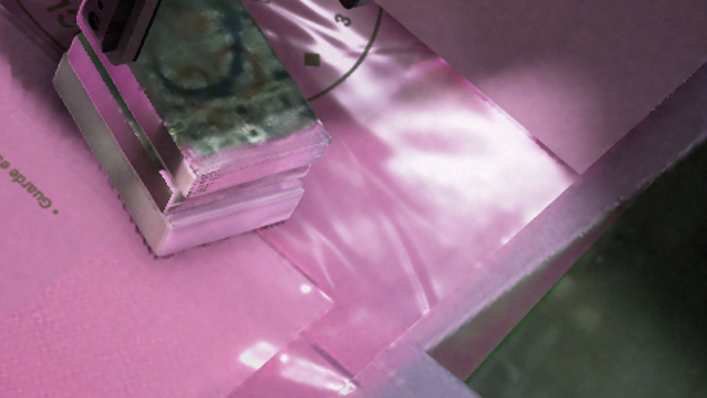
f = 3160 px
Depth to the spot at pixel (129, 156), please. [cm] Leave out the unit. 106.5
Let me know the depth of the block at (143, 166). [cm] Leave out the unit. 105.9
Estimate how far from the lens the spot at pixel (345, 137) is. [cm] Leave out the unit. 114.1
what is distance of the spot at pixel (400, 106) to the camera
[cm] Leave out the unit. 115.9
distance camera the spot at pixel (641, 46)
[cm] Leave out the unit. 121.2
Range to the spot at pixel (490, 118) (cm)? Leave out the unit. 117.0
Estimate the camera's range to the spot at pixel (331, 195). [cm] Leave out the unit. 112.2
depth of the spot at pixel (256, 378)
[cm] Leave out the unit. 106.0
